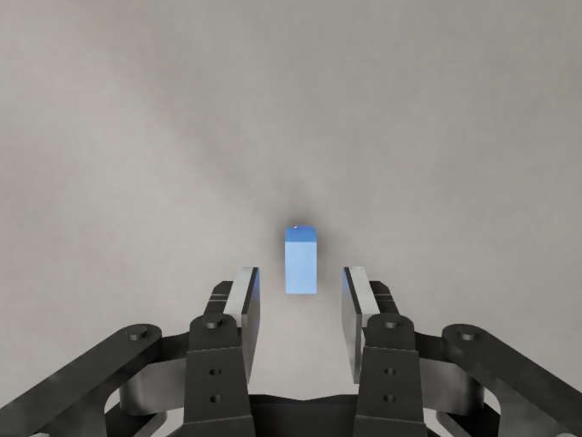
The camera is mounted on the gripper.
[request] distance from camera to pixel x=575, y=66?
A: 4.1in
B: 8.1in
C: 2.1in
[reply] B: 8.1in
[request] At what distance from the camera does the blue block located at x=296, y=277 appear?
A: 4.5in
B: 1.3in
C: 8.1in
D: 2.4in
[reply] C: 8.1in
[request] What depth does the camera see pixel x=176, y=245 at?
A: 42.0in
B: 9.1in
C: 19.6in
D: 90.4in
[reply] B: 9.1in
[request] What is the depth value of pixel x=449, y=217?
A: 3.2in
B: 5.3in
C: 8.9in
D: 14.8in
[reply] C: 8.9in
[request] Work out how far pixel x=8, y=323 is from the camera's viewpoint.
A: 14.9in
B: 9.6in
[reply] B: 9.6in
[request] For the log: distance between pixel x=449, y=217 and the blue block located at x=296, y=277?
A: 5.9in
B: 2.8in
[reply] B: 2.8in
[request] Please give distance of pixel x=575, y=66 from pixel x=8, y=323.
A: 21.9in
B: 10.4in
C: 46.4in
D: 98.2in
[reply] B: 10.4in
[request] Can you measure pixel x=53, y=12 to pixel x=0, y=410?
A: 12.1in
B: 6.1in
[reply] B: 6.1in
